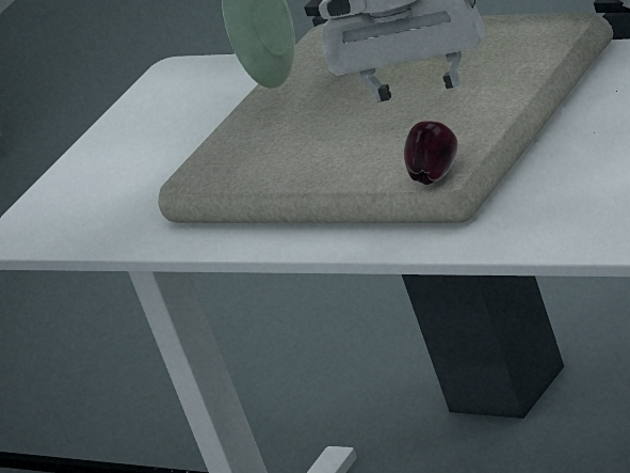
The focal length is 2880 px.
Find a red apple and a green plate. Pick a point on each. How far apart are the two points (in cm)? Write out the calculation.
Red apple: at (423, 161), depth ≈ 353.6 cm
Green plate: at (271, 27), depth ≈ 383.7 cm
Gap across the image ≈ 27.0 cm
Depth gap = 383.7 − 353.6 = 30.1 cm
Total distance = √(gap across the image² + depth gap²) = √(27.0² + 30.1²) = 40.4 cm
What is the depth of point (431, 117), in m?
3.725
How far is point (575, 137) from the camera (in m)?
3.677
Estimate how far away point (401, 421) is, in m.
4.592
